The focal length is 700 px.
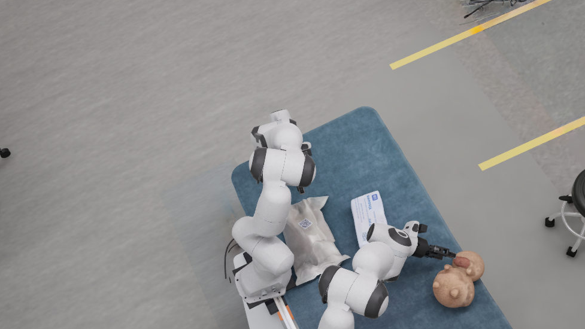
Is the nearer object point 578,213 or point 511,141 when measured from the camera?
point 578,213

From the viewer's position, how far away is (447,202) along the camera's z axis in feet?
11.81

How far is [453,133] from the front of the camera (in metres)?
3.77

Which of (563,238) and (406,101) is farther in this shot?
(406,101)

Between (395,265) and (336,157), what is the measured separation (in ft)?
2.23

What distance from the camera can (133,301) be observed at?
3.52 m

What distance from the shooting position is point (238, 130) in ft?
12.81

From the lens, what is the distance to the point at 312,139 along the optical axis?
117.77 inches

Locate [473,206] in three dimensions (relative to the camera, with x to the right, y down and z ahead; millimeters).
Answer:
(931, 214, 3578)

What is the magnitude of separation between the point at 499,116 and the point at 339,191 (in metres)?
1.36

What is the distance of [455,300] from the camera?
253.1 centimetres

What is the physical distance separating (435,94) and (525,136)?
21.08 inches

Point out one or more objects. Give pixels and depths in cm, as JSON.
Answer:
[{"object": "tan plush toy", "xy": [451, 283], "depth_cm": 253.8}, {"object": "stool", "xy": [583, 189], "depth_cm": 309.3}]

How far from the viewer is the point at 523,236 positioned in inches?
137.10

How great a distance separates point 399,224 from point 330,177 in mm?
349

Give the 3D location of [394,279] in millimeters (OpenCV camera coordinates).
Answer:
(357, 400, 2427)

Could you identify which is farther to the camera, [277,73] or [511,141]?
[277,73]

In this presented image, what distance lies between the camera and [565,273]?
11.092 ft
